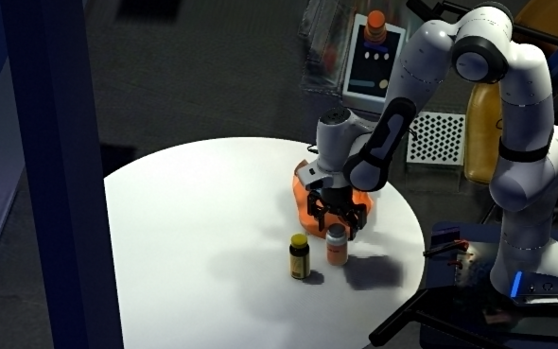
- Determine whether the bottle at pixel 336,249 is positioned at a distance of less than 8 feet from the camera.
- No
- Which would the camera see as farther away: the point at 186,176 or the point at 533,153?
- The point at 186,176
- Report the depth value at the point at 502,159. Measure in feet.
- 11.8 feet
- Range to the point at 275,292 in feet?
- 12.9 feet
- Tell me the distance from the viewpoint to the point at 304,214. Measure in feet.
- 13.4 feet
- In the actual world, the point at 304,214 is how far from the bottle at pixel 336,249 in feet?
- 0.5 feet
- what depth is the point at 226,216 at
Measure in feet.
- 13.6 feet
